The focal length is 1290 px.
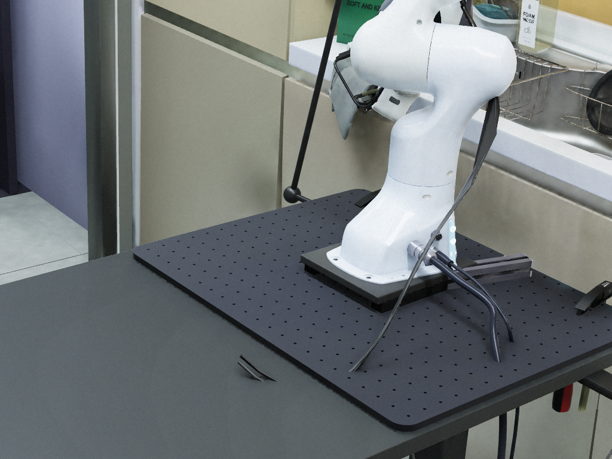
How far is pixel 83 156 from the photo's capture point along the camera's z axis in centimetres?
392.1

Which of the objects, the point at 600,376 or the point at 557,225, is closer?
the point at 600,376

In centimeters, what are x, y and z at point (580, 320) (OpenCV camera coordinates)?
(42.3, 14.1, 199.5)

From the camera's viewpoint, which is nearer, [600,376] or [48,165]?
[600,376]

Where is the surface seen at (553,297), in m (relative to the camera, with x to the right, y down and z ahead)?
(0.395, 0.108, 2.065)

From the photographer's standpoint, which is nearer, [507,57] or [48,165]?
[507,57]

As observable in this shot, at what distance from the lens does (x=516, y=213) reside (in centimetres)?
249.1

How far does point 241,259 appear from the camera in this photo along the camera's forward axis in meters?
2.138

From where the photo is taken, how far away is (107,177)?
3.618 metres

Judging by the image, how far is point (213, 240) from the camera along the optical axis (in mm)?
2202

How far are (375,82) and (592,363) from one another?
0.539m

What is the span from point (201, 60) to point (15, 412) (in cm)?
171.1

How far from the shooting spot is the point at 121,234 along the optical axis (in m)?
3.716

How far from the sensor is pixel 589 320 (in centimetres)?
199.8

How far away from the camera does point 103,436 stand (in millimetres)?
1660

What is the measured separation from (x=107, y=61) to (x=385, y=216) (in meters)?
1.645

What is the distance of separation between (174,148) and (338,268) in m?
1.496

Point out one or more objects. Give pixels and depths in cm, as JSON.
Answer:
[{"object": "wire dish rack", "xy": [562, 66], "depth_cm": 292.5}, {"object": "clear soap bottle", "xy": [531, 36], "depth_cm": 299.1}]
